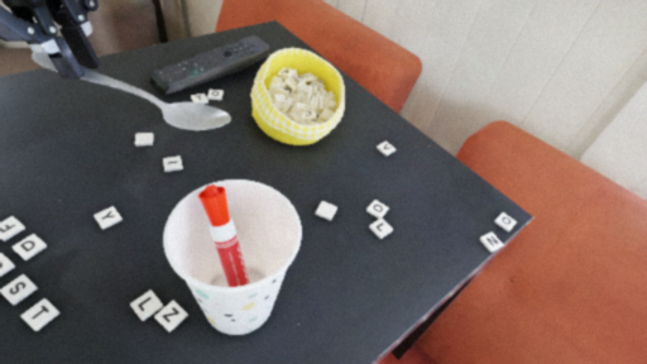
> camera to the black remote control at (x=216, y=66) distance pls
53.2 cm
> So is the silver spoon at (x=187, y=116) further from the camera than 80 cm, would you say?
No
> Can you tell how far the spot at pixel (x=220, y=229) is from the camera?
26.3 cm
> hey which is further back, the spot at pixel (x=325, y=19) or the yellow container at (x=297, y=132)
The spot at pixel (x=325, y=19)
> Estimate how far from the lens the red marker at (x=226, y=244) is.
26.9 cm
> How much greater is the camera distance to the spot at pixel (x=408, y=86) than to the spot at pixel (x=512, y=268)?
16.1 cm
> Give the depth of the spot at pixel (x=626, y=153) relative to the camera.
58.0 cm
